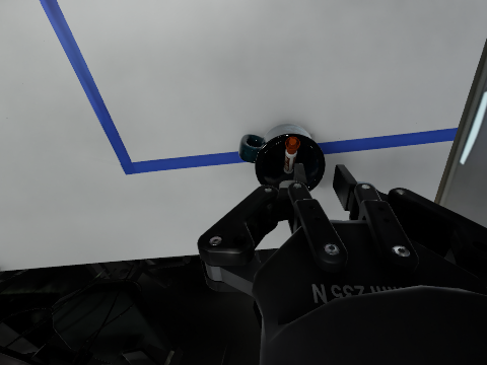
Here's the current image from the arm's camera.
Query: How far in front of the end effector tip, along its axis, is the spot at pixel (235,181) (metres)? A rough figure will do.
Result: 0.20 metres.
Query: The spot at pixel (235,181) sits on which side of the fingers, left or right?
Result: Left.
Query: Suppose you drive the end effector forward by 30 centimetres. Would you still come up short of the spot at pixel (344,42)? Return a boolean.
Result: False
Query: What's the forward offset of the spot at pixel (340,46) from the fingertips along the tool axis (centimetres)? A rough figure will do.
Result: 21 centimetres.
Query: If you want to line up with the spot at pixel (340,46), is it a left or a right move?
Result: Right.
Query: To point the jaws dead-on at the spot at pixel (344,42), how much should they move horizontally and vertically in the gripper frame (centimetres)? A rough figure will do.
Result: 6 centimetres to the right, 12 centimetres up.
